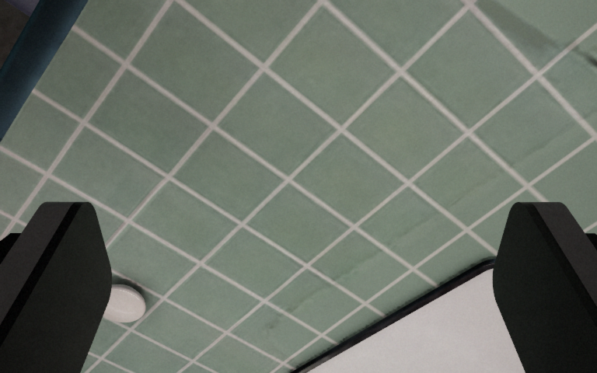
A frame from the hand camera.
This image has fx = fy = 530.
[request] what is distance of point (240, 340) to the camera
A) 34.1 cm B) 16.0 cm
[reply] A)
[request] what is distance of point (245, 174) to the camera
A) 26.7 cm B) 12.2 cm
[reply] A)
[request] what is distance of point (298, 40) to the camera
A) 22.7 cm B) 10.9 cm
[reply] A)
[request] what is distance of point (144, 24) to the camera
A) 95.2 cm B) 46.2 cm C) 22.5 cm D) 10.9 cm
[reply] C)
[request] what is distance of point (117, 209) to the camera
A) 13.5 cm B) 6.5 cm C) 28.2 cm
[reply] C)
